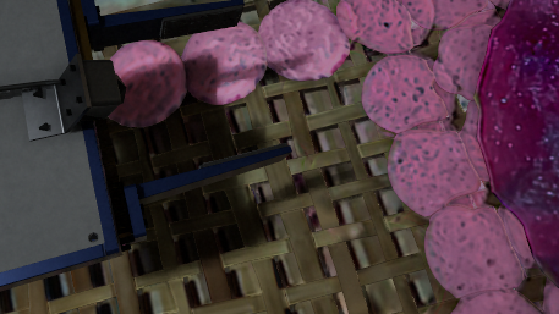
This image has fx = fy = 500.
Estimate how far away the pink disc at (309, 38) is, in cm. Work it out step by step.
Physical size: about 7.2 cm
Edge pixels: (266, 50), (342, 29)
Size in pixels = sqrt((342 - 266)^2 + (50 - 29)^2) = 79 px
Distance from the camera = focal length * physical size / size in pixels = 500 * 7.2 / 79 = 45.6 cm
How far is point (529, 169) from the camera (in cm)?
40.1
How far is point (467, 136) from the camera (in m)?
0.42
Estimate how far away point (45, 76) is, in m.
0.26
